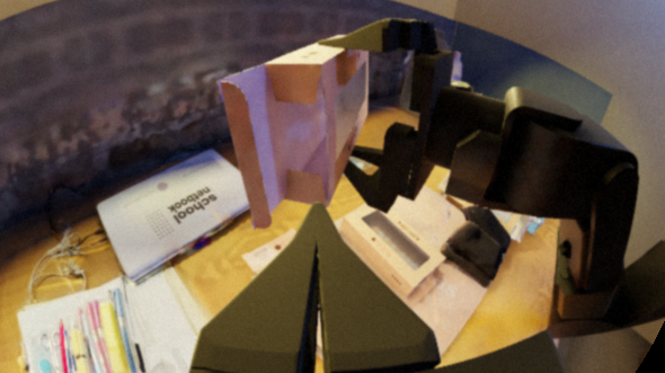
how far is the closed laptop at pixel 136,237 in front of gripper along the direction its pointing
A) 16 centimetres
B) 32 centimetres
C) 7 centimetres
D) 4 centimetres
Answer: A
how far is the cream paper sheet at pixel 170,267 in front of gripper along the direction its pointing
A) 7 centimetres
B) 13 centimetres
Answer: B
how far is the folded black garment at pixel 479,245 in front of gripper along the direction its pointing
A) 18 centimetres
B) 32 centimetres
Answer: A
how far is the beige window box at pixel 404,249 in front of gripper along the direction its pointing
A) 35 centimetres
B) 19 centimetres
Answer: B
